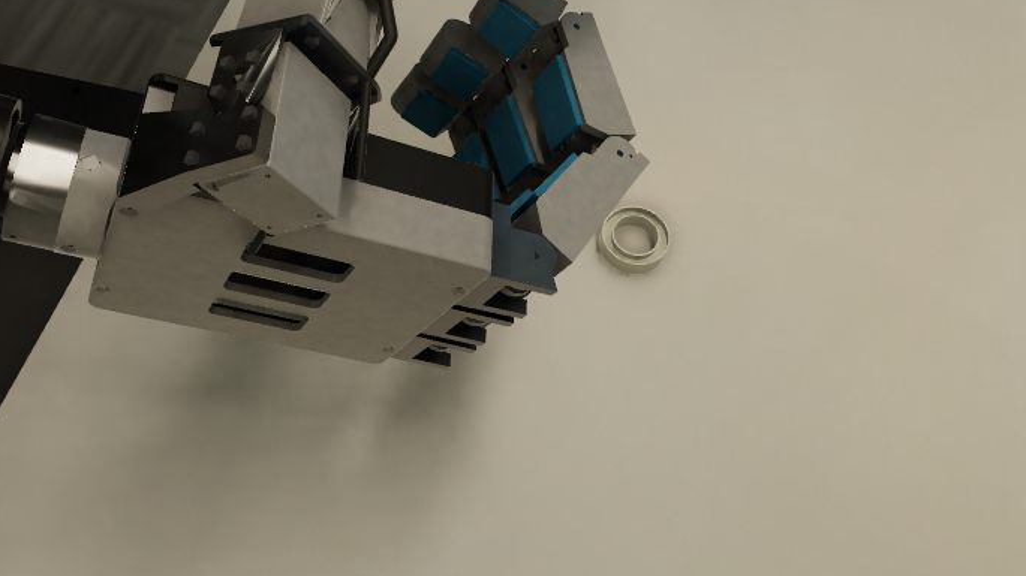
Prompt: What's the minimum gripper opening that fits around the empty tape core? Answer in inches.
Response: Roughly 1.5 inches

